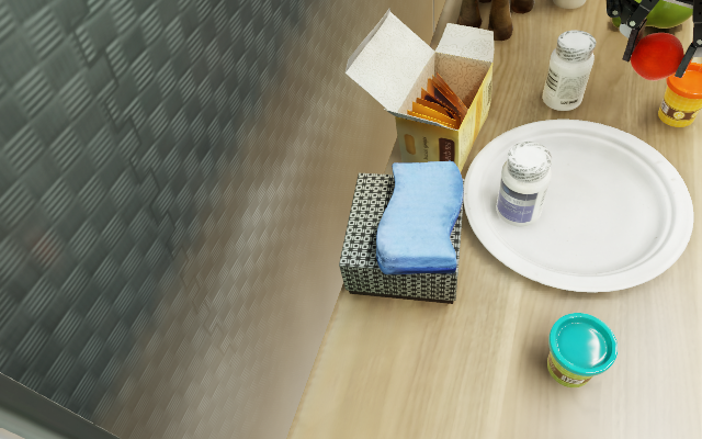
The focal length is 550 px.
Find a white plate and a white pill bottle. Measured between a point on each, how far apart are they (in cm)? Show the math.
White plate: pixel (601, 200), depth: about 56.9 cm
White pill bottle: pixel (569, 89), depth: about 62.1 cm
Gap across the image: about 12.8 cm
Depth gap = 62.1 - 56.9 = 5.2 cm
Distance = sqrt(gap across the image^2 + depth gap^2) = sqrt(12.8^2 + 5.2^2) = 13.8 cm
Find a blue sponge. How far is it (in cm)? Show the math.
Location: (434, 200)
Edge pixels: (381, 217), (457, 217)
Size in the image = 457 - 381 = 76 px
Real size: about 6.9 cm
Depth = focal length * real size / size in the image = 550 * 6.9 / 76 = 49.9 cm
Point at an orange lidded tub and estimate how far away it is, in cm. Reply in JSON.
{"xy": [684, 108], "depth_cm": 58.9}
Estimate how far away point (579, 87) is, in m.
0.621
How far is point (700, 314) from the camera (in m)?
0.489
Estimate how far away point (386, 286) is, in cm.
51.3
